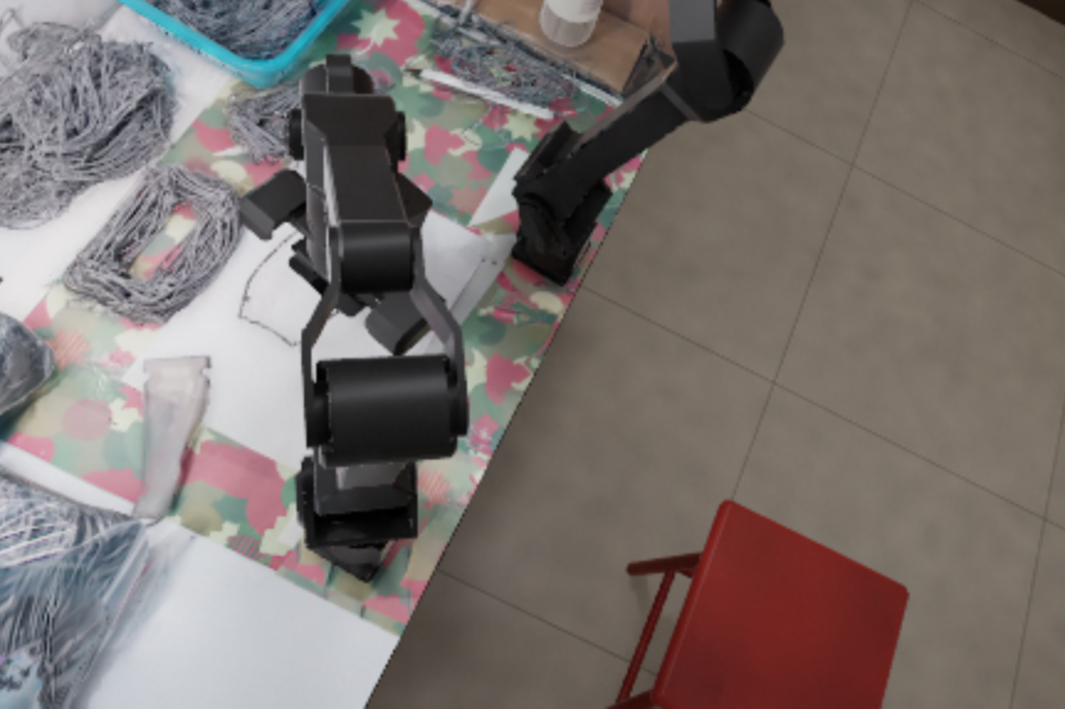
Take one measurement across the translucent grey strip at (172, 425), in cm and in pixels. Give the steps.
True size ~ 13.9 cm
Edges: (166, 510), (178, 356)
Apparent size = sqrt((178 - 166)**2 + (510 - 356)**2) = 154 px
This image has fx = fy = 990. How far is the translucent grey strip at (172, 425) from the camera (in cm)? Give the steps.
Distance = focal length * true size / apparent size = 990 * 13.9 / 154 = 89.4 cm
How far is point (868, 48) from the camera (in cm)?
237.8
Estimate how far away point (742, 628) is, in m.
1.22
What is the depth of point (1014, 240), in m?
2.24
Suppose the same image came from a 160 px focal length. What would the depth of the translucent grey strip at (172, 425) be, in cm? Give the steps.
Distance = focal length * true size / apparent size = 160 * 13.9 / 154 = 14.4 cm
